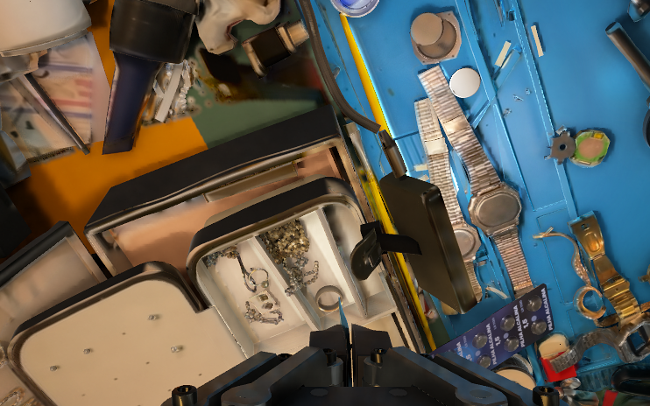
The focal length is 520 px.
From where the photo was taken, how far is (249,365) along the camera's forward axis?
13.3cm

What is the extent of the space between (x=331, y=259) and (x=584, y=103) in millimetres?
197

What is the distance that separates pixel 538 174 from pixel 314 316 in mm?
187

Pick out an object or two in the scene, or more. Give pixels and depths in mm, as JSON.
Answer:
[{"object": "black rectangular box", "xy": [412, 220], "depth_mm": 259}, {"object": "gold watch band", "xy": [591, 240], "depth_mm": 384}, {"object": "small adapter", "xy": [289, 39], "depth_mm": 325}]

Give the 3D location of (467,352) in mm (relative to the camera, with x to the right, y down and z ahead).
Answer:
(108, 114, 397)

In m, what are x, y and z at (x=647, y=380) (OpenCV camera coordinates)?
(0.280, 0.154, 0.453)

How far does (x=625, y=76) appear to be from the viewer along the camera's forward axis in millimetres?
336

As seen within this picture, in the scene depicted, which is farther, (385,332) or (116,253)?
(116,253)

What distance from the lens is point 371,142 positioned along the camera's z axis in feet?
1.184

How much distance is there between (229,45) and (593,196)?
274 millimetres

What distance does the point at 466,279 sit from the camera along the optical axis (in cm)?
26.1

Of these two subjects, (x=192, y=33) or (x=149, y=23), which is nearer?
(x=149, y=23)

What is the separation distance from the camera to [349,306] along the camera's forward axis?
13.59 inches

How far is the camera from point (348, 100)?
0.349m

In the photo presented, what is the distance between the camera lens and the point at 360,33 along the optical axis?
0.337 metres

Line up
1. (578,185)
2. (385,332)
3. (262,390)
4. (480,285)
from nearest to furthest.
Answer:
(262,390)
(385,332)
(578,185)
(480,285)

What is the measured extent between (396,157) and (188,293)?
14.7 cm

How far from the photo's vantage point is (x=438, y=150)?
14.14 inches
